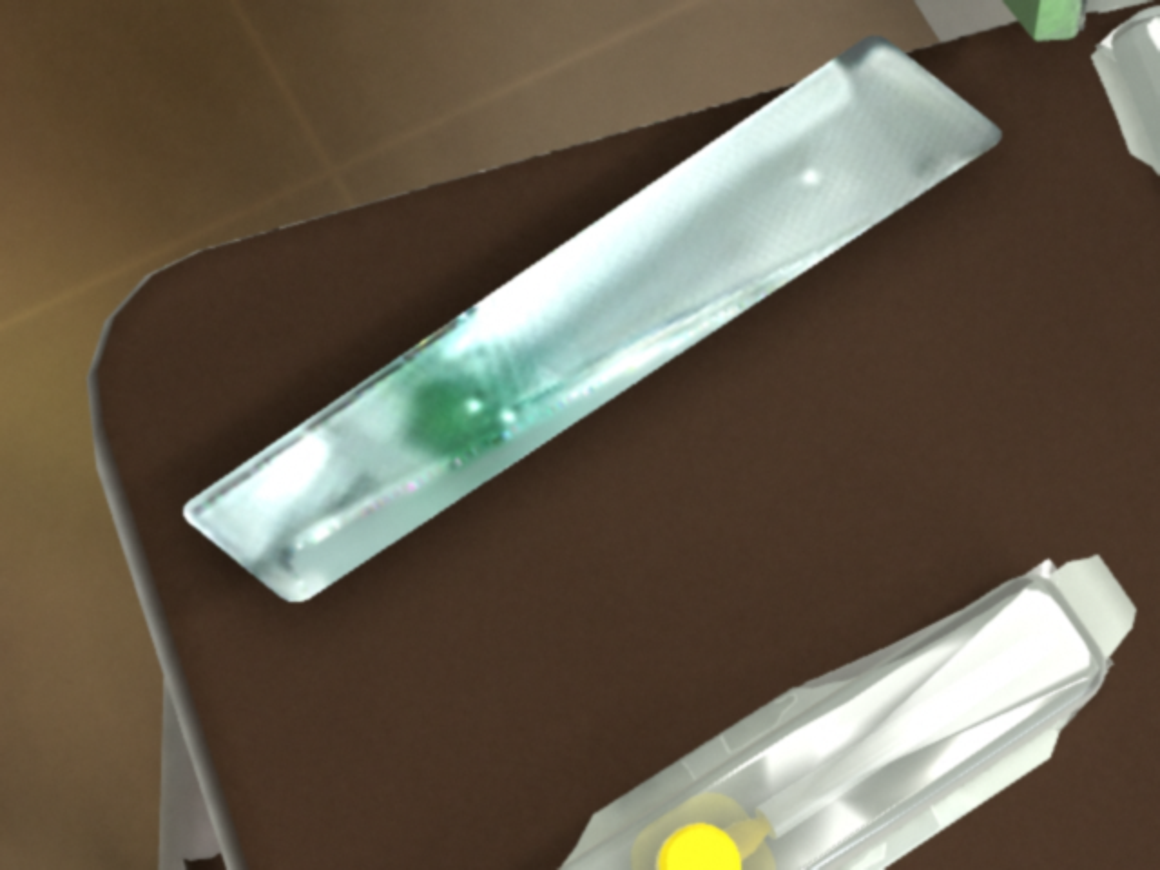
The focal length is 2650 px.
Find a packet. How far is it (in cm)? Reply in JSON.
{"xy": [930, 762], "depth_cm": 40.7}
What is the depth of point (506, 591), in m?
0.415
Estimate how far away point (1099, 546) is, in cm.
43.2
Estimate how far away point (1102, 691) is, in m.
0.424
